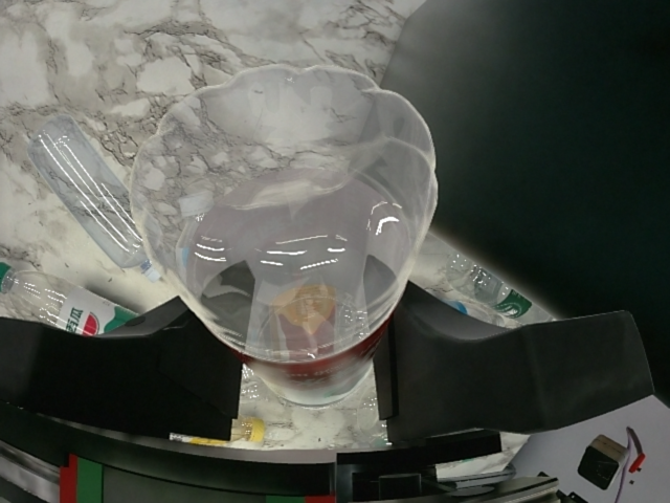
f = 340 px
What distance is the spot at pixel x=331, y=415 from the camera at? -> 42.3 centimetres.
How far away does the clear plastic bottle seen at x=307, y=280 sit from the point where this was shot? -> 4.7 centimetres.
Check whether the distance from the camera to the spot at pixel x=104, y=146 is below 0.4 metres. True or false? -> True.
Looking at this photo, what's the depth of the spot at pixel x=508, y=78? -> 11.6 centimetres.
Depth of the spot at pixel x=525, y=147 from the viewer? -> 10.1 centimetres.
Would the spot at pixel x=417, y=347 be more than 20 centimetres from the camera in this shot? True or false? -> False.
